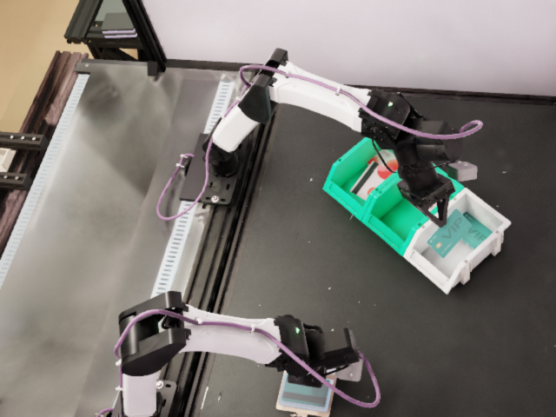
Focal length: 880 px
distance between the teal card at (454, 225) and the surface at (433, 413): 0.35 m
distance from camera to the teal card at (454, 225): 1.66 m
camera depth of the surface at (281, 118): 2.05 m
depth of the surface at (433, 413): 1.62 m
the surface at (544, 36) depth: 1.86 m
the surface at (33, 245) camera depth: 1.98 m
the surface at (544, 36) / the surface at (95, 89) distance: 1.08 m
